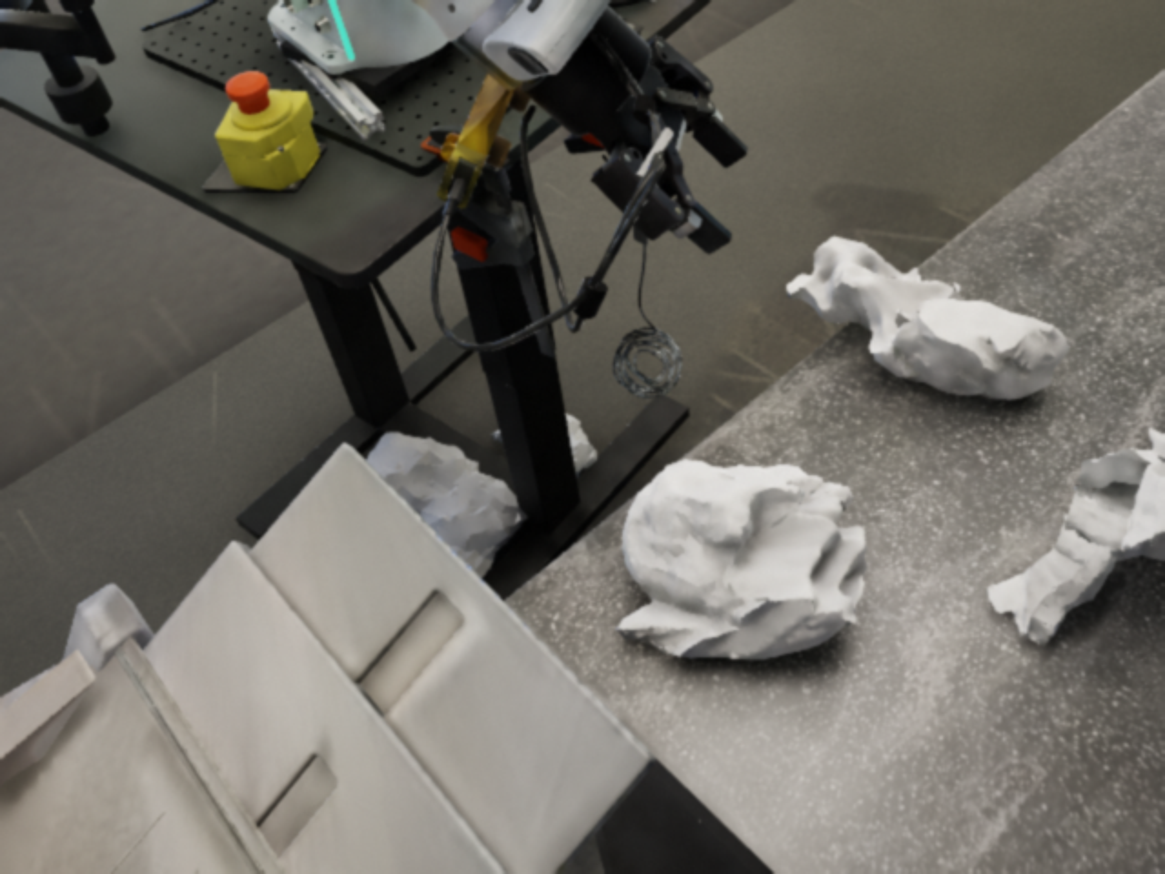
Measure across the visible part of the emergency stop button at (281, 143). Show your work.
True size: about 10.3 cm
Endpoints: (218, 128), (323, 153)
Size in the image = sqrt((323 - 218)^2 + (153 - 128)^2) = 108 px
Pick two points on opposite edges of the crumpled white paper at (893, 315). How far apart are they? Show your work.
True size: about 18.9 cm
Endpoints: (800, 275), (1050, 383)
Size in the image = sqrt((1050 - 800)^2 + (383 - 275)^2) = 272 px
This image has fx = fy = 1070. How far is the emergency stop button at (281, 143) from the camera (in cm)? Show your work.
Distance = focal length * true size / size in the image = 1070 * 10.3 / 108 = 102.0 cm
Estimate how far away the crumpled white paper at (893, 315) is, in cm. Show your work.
Distance = focal length * true size / size in the image = 1070 * 18.9 / 272 = 74.3 cm
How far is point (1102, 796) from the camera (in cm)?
56.4
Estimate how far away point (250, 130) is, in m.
0.998
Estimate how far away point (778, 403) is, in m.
0.761
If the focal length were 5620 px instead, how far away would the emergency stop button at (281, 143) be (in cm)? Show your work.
Distance = focal length * true size / size in the image = 5620 * 10.3 / 108 = 536.0 cm
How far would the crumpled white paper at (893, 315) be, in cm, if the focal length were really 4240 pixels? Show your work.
Distance = focal length * true size / size in the image = 4240 * 18.9 / 272 = 294.6 cm
